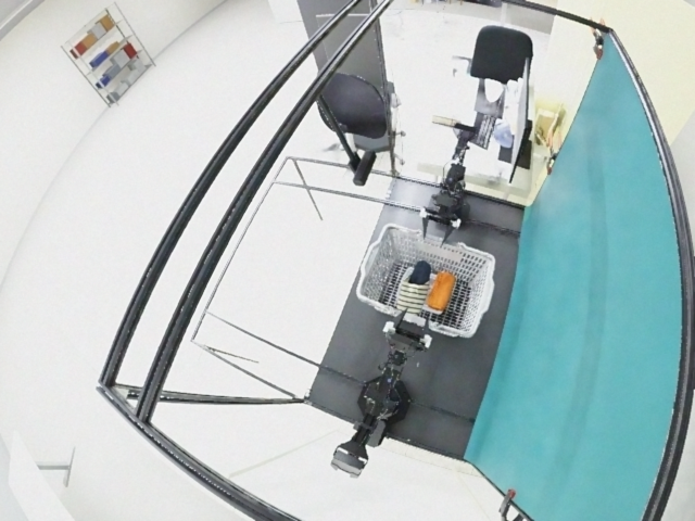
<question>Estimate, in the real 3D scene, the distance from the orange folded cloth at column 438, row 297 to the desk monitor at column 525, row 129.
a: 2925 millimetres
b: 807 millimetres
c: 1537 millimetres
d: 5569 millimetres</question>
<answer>b: 807 millimetres</answer>
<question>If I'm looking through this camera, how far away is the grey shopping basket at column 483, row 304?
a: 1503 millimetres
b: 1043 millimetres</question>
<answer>b: 1043 millimetres</answer>
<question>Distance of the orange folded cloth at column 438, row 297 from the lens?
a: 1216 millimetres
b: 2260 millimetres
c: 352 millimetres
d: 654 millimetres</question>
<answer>a: 1216 millimetres</answer>
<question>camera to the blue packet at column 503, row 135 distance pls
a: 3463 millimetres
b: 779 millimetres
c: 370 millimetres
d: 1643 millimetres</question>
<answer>d: 1643 millimetres</answer>
